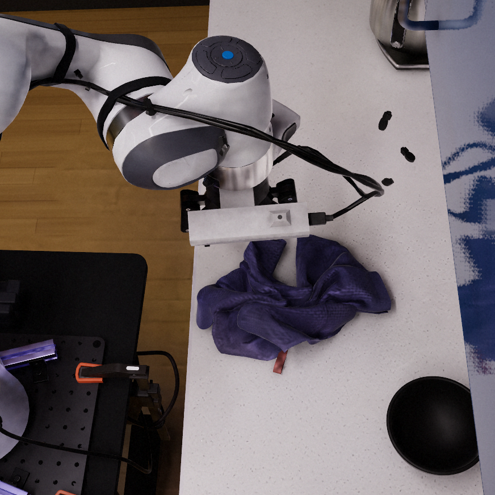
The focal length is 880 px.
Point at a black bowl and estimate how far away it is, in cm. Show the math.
Location: (445, 423)
Opposite edges: (424, 377), (437, 475)
Size in the image = √((437 - 424)² + (475 - 377)²) = 99 px
True size ≈ 12.0 cm
Depth = focal length · true size / size in the image = 880 · 12.0 / 99 = 106.7 cm
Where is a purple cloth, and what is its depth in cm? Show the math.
Location: (324, 287)
Opposite edges: (212, 337), (354, 257)
Size in the image = √((354 - 212)² + (337 - 257)²) = 163 px
True size ≈ 22.7 cm
Depth = focal length · true size / size in the image = 880 · 22.7 / 163 = 122.6 cm
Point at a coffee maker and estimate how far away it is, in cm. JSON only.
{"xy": [398, 59], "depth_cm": 143.8}
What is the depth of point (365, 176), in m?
0.861
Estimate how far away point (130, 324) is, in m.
1.317
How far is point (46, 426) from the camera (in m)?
1.229
